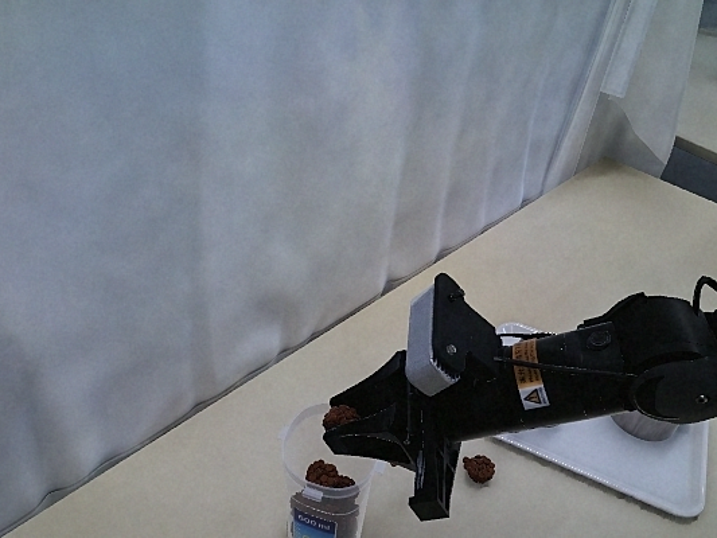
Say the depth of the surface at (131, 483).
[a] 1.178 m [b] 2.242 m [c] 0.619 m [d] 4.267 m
c
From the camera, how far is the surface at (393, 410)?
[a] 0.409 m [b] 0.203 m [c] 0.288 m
a
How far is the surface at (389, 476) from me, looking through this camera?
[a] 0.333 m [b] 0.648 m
b
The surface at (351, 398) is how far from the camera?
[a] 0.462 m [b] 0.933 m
a
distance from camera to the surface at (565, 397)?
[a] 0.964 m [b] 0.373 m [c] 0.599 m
b
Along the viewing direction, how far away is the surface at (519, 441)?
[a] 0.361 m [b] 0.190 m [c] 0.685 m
c
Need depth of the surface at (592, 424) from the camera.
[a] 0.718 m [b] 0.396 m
a
